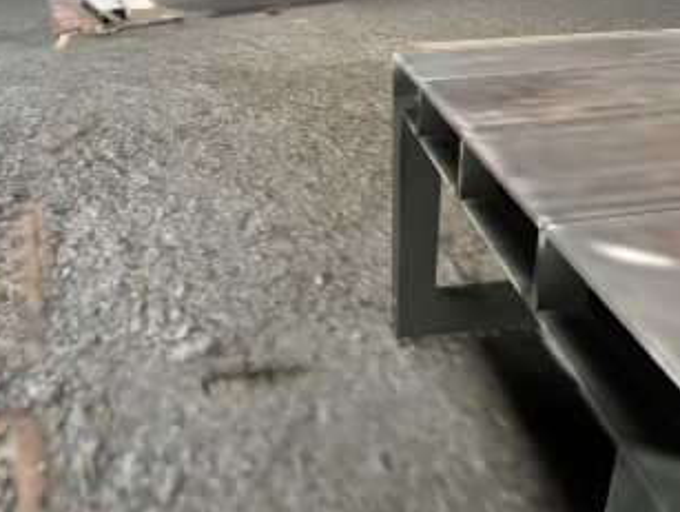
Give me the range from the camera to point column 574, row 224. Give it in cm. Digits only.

13.1

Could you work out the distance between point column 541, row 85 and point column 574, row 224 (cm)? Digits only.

11.1

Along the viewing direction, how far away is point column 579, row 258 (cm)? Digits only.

12.0

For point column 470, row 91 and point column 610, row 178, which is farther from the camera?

point column 470, row 91

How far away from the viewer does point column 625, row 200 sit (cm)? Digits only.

13.9

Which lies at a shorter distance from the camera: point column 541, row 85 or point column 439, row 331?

point column 541, row 85

